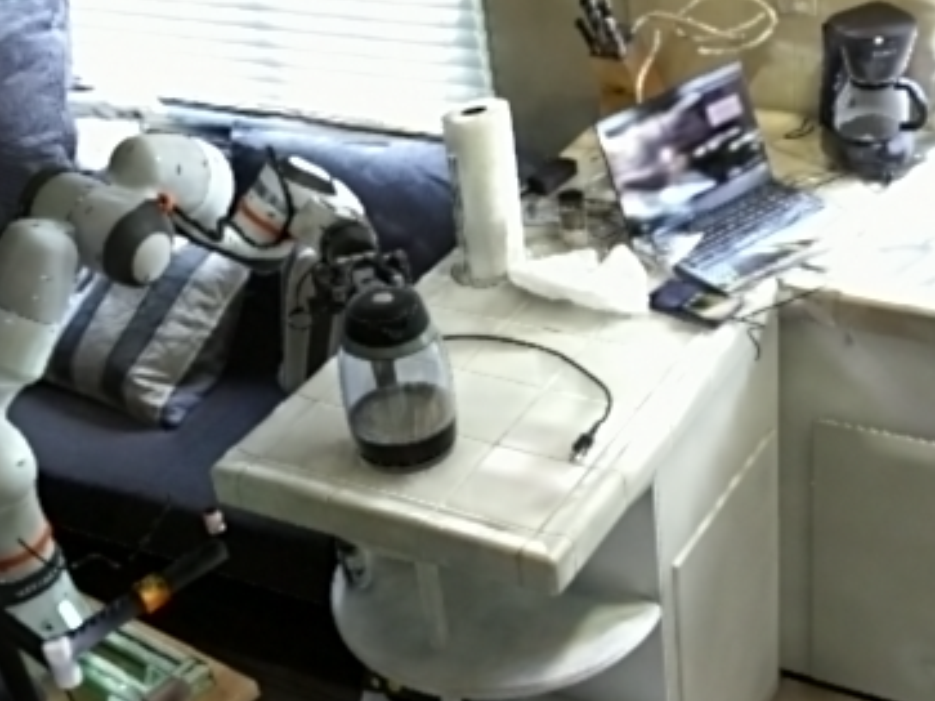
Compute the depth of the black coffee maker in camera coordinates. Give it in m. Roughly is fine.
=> 2.7m
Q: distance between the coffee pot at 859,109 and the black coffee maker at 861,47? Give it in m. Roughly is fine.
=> 0.1m
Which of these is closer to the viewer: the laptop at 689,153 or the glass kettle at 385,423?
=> the glass kettle
